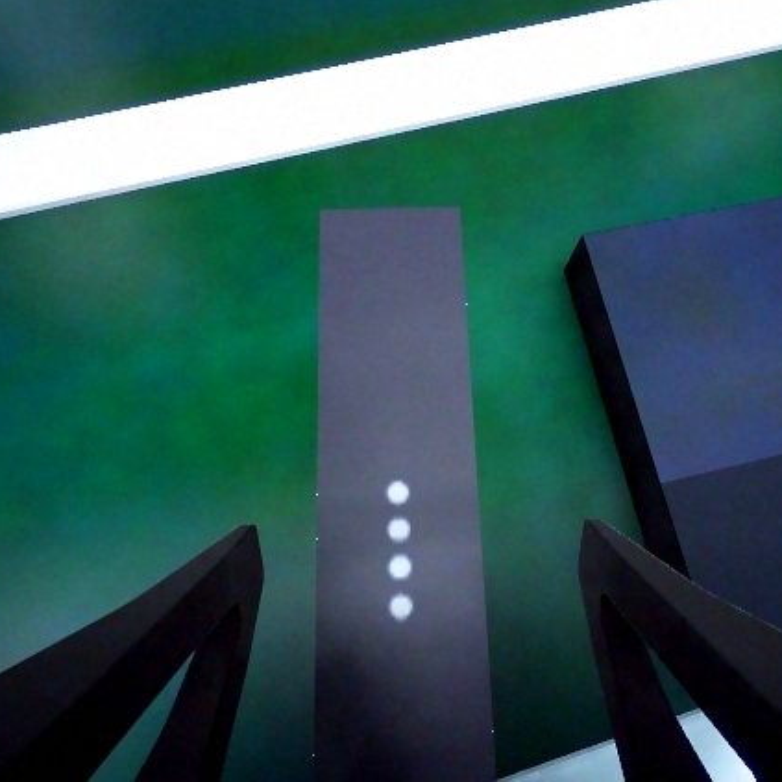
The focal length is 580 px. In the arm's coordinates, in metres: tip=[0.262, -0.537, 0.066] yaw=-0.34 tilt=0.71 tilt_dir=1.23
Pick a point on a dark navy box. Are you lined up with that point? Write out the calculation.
Dark navy box: pixel (721, 435)
Going straight down, the gripper lands at: (422, 544)
Gap right in the image ≈ 0.111 m
Gap up in the image ≈ 0.035 m
Image right, in the arm's axes = (cos(yaw), sin(yaw)) = (cos(-0.34), sin(-0.34)) = (0.943, -0.333)
Image up, in the arm's axes = (-sin(yaw), cos(yaw)) = (0.333, 0.943)
Move = gap right * image right + gap up * image up = 0.111 * (0.943, -0.333) + 0.035 * (0.333, 0.943) = (0.116, -0.004) m
Goal = tip + move = (0.262, -0.537) + (0.116, -0.004) = (0.378, -0.541) m
Distance to move = sqrt(0.116^2 + (-0.004)^2) = 0.116 m
Lined up (within 0.02 m)? 0.116 >= 0.02, so no
